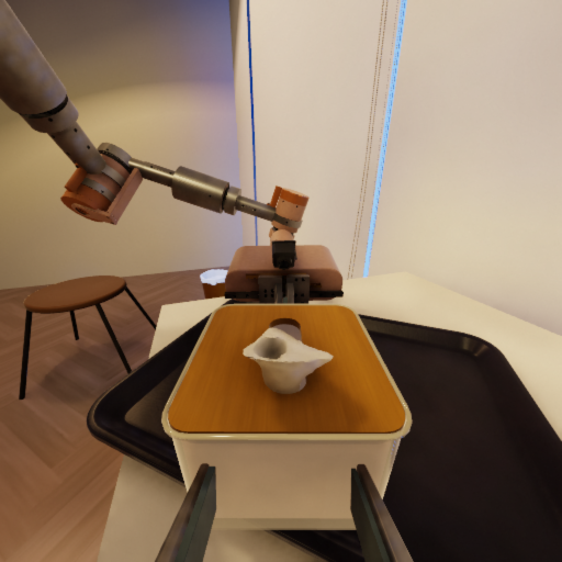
### Compute the depth of the spot at pixel (x=273, y=323) in camera coordinates. Answer in m. No need to be exact. Reply in plain English.
The spot at pixel (x=273, y=323) is at a depth of 0.19m.

### Tell me: the spot at pixel (x=493, y=314) or the spot at pixel (x=53, y=378), which is nearer the camera? Reply in plain English.
Weighing the spot at pixel (x=493, y=314) against the spot at pixel (x=53, y=378) for camera distance, the nearer is the spot at pixel (x=493, y=314).

### Could you figure out which of the spot at pixel (x=405, y=205) and the tissue box seen at (x=299, y=456) is farther away? Reply in plain English.
Comparing how far the spot at pixel (x=405, y=205) and the tissue box seen at (x=299, y=456) are from the camera, the farther is the spot at pixel (x=405, y=205).

### distance from camera to the spot at pixel (x=35, y=379), in m? No need to be exact. Reply in plain English.
From the lens, the spot at pixel (x=35, y=379) is about 1.37m away.

### How far is the spot at pixel (x=416, y=442) from where the picture was taken, in m? No need to be exact. Reply in plain English.
In this image, the depth of the spot at pixel (x=416, y=442) is roughly 0.22m.

